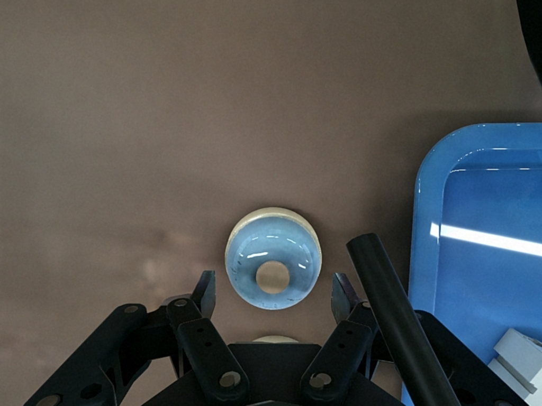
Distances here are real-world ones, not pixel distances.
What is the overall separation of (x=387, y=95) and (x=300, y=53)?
0.06 m

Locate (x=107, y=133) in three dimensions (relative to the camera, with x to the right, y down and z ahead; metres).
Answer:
(-0.111, -0.047, 0.219)

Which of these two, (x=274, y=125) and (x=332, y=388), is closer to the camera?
(x=332, y=388)

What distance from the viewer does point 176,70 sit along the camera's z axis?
0.691 feet

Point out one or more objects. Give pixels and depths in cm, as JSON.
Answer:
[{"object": "blue bell", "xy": [273, 274], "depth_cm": 18.7}]

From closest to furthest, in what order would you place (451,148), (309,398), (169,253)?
(309,398)
(451,148)
(169,253)

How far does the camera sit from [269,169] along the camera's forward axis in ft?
0.73

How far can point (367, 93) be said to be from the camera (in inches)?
8.34

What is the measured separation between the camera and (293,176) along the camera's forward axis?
8.76 inches

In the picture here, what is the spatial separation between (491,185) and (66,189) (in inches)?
11.49

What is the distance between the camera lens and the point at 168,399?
0.09 m

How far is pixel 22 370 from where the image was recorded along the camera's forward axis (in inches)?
9.99

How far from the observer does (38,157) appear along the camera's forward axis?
0.22m

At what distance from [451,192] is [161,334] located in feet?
0.65

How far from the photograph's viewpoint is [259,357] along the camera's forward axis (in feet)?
0.36

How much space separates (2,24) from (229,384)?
25.8cm

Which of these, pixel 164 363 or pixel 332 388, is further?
pixel 164 363

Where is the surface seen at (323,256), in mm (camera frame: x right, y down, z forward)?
(38, 38, 233)
